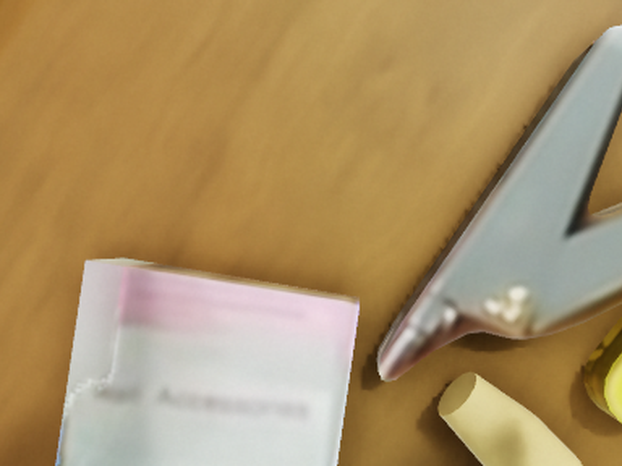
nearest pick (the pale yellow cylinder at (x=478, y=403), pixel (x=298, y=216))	the pale yellow cylinder at (x=478, y=403)
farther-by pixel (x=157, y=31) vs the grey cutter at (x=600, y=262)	2.7 cm
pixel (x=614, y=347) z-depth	11.5 cm
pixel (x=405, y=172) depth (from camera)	12.9 cm
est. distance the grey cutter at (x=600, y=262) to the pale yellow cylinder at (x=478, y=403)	4.8 cm
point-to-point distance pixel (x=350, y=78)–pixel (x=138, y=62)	6.4 cm
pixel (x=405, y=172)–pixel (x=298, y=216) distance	3.4 cm
